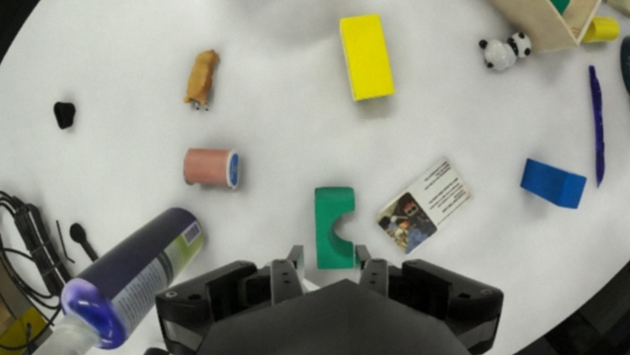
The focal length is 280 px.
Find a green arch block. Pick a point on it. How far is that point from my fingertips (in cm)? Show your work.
Where the fingertips would meet: at (329, 260), depth: about 18.5 cm
Green arch block: at (327, 250), depth: about 21.3 cm
Forward = object depth - fingertip depth = 21.3 - 18.5 = 2.8 cm
Right of the fingertips: about -0.2 cm
Down from the fingertips: about 0.1 cm
Straight-line distance = sqrt(forward^2 + right^2 + down^2) = sqrt(2.8^2 + (-0.2)^2 + 0.1^2) = 2.8 cm
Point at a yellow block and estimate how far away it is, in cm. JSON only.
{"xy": [363, 37], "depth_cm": 17.5}
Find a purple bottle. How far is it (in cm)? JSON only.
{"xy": [113, 296], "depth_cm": 11.4}
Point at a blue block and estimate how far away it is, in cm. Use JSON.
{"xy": [561, 191], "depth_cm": 17.5}
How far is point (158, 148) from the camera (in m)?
0.221
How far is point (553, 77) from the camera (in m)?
0.207
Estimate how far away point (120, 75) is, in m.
0.202
